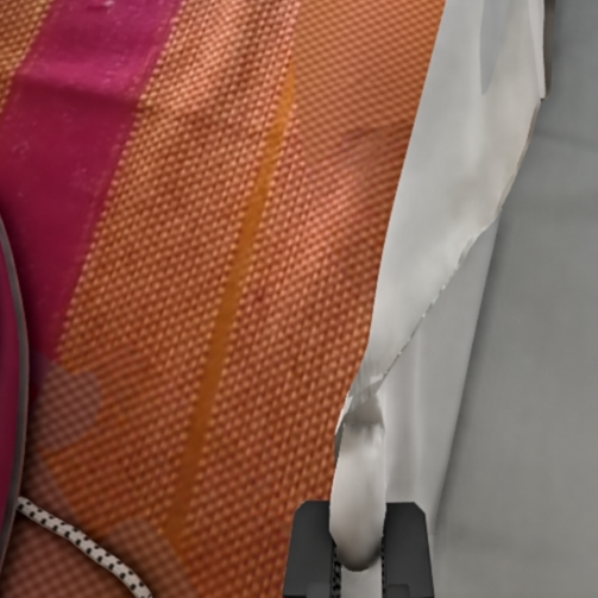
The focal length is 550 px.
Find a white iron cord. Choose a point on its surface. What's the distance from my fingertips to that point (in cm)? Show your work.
Where the fingertips would meet: pixel (361, 499), depth ~ 11.8 cm
White iron cord: pixel (46, 522), depth ~ 26.9 cm
Ahead = object depth - fingertip depth = 26.9 - 11.8 = 15.1 cm
Right of the fingertips ~ -15.6 cm
Down from the fingertips ~ 7.8 cm
Total distance = sqrt(ahead**2 + right**2 + down**2) = sqrt(15.1**2 + (-15.6)**2 + 7.8**2) = 23.1 cm
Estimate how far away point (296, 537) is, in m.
0.102
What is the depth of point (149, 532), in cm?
27.3
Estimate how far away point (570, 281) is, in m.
0.294
